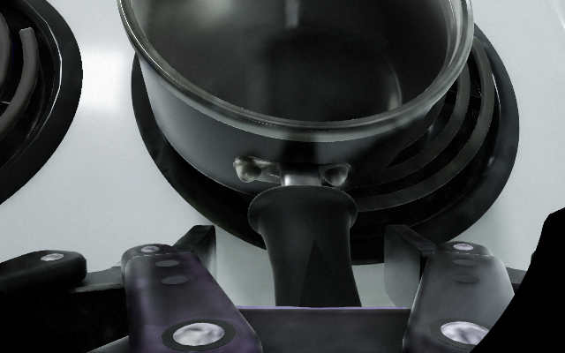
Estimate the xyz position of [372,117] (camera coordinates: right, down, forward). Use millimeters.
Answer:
(32, -21, 153)

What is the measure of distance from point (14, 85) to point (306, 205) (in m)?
0.241

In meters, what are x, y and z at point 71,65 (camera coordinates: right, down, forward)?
(-0.120, -0.063, 0.245)

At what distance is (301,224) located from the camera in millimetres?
130

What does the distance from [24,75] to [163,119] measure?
94 mm

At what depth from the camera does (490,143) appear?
0.261 metres

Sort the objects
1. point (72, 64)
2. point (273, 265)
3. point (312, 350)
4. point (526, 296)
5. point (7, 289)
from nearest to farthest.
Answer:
point (526, 296) < point (312, 350) < point (7, 289) < point (273, 265) < point (72, 64)

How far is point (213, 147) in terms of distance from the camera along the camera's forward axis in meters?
0.175

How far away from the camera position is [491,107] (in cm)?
25.2

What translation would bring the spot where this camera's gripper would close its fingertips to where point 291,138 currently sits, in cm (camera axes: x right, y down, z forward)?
(-0.2, -3.9, 0.7)

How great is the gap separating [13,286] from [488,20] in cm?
33.0

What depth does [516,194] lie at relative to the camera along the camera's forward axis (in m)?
0.244

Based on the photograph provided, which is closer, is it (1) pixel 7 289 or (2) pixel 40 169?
(1) pixel 7 289

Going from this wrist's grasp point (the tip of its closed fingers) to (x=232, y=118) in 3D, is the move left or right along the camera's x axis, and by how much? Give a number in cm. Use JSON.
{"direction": "left", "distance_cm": 2.2}

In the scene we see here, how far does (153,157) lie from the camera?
0.743 feet

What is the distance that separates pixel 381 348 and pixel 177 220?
17.4 cm

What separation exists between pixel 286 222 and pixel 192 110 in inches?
2.32

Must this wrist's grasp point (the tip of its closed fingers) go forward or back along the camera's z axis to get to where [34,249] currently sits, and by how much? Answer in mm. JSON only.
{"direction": "forward", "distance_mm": 56}

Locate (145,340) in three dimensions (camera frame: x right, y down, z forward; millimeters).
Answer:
(-13, 16, 41)

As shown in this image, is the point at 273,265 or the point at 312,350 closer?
the point at 312,350

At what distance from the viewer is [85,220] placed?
8.21 inches

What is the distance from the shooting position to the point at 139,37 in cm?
15.6

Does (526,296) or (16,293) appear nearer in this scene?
(526,296)

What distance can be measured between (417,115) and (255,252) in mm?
101

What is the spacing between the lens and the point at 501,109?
0.267 metres

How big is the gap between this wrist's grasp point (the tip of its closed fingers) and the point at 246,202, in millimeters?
94

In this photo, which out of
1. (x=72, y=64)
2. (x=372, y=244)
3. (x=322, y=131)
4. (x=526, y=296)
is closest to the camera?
(x=526, y=296)
